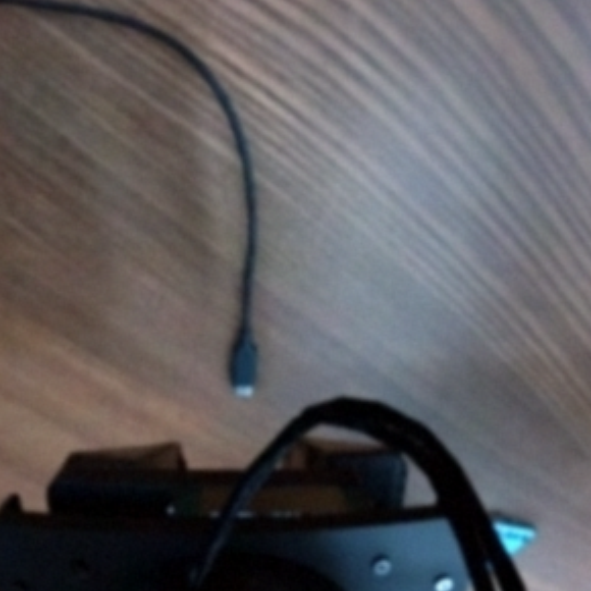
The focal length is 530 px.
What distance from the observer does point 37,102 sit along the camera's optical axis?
17.8 centimetres

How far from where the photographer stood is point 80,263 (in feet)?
0.709

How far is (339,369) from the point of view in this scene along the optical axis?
0.262 meters

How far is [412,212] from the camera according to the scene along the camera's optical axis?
222 millimetres

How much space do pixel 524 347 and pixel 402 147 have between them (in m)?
0.135

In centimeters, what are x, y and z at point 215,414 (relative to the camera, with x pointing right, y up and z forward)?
(-4.2, -6.3, 27.0)

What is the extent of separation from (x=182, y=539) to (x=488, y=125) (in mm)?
193

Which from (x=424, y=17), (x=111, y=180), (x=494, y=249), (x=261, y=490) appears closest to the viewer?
(x=261, y=490)

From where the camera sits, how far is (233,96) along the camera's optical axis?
188 mm

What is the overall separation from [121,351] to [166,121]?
114 mm

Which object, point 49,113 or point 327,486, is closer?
point 327,486

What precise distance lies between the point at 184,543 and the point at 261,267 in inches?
5.95

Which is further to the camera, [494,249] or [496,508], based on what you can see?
[496,508]

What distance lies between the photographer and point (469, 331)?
0.849 feet

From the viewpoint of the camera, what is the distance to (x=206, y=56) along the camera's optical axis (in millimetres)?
179

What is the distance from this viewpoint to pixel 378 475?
4.71 inches

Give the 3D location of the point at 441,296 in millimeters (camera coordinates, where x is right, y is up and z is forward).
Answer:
(70, 0, 246)
